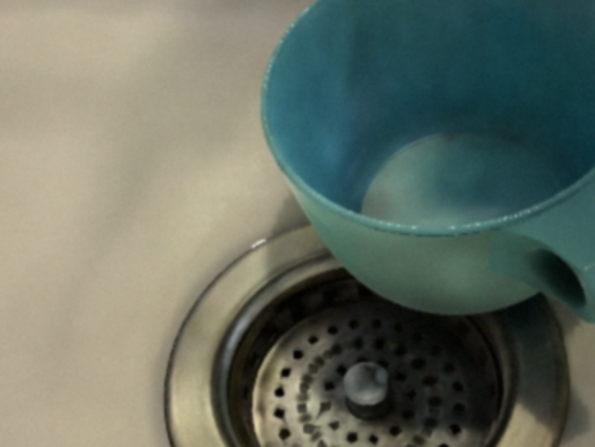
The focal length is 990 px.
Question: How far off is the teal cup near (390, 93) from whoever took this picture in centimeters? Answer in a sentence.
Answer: The picture puts the teal cup near (390, 93) at a depth of 32.0 centimetres.

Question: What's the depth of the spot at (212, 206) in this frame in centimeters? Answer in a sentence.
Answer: The z-distance from the camera to the spot at (212, 206) is 33.3 centimetres.

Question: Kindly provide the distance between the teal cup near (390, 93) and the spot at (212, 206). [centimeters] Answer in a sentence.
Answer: Between the teal cup near (390, 93) and the spot at (212, 206), the distance is 7.0 centimetres.

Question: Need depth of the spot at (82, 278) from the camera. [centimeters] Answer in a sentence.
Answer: The picture puts the spot at (82, 278) at a depth of 32.1 centimetres.

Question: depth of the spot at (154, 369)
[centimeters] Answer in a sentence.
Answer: The camera is separated from the spot at (154, 369) by 29.8 centimetres.

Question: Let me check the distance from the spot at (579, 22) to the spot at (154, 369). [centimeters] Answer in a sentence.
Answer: Measured in 3D, the distance from the spot at (579, 22) to the spot at (154, 369) is 15.8 centimetres.

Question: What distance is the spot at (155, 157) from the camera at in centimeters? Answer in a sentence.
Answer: The camera sees the spot at (155, 157) at a depth of 34.9 centimetres.

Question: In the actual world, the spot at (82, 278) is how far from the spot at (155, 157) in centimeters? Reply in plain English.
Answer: Straight-line distance, the spot at (82, 278) to the spot at (155, 157): 5.4 centimetres.

